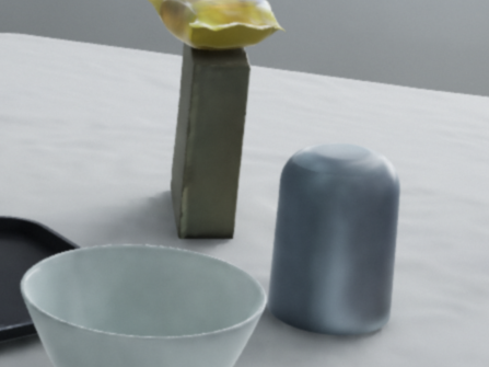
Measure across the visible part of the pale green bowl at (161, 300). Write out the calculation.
True span ≈ 9.7 cm
Opposite edges: (39, 335), (250, 335)
Span in the image = 250 − 39 = 211 px
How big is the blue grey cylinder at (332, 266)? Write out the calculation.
True span ≈ 10.8 cm
Opposite edges: (326, 333), (345, 143)
Span in the image = √((345 − 326)² + (333 − 143)²) = 191 px
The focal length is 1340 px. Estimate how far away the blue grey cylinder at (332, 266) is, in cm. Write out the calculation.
Depth = focal length × true span ÷ span in the image = 1340 × 10.8 ÷ 191 = 75.8 cm
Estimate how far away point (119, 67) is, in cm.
136.1
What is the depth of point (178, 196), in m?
0.90
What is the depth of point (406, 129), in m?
1.21
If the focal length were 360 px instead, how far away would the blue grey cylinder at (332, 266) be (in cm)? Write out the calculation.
Depth = focal length × true span ÷ span in the image = 360 × 10.8 ÷ 191 = 20.4 cm
